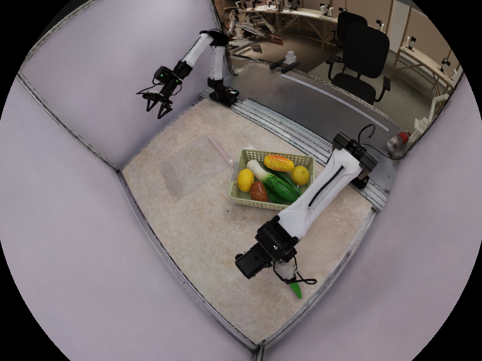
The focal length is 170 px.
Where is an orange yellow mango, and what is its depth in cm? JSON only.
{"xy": [269, 160], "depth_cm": 62.7}
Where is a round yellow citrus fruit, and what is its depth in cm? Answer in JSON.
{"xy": [300, 177], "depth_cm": 59.9}
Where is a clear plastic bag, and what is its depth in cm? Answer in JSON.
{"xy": [194, 173], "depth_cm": 72.8}
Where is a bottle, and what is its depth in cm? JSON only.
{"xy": [401, 140], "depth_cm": 58.3}
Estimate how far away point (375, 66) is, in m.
1.069
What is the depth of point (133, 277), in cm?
36.8
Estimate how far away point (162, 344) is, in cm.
22.5
